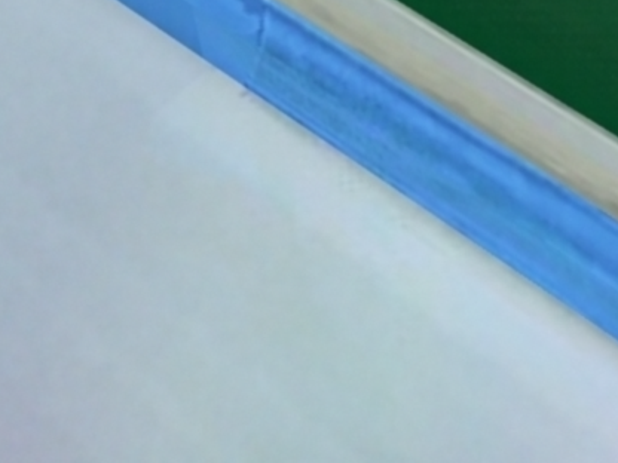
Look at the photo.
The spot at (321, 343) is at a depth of 6.9 inches.
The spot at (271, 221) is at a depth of 7.7 inches.
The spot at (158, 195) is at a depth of 8.1 inches.
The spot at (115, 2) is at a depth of 9.6 inches.
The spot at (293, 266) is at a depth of 7.4 inches.
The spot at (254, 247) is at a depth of 7.6 inches.
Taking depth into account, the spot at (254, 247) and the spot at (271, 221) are 0.3 inches apart.
